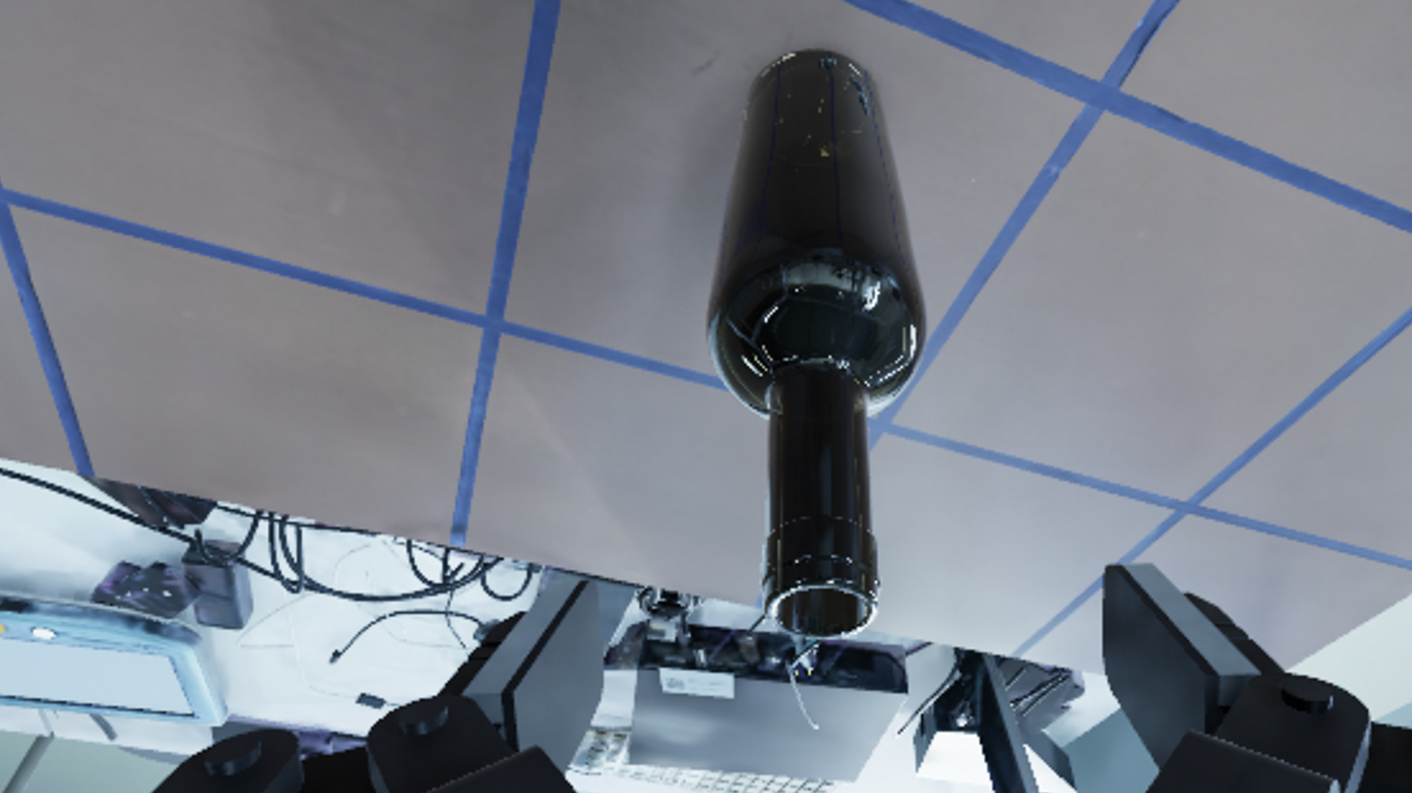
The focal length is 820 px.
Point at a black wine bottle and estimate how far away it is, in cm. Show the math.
Pixel: (855, 318)
Opposite edges: (706, 325), (920, 361)
Span in the image = √((920 − 706)² + (361 − 325)²) = 217 px
Real span ≈ 6.7 cm
Distance from the camera = focal length × real span ÷ span in the image = 820 × 6.7 ÷ 217 = 25.3 cm
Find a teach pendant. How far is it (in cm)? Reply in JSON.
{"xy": [85, 661], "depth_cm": 84.6}
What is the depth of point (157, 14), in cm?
34.7
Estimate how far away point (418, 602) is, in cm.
82.7
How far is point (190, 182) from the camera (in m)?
0.402
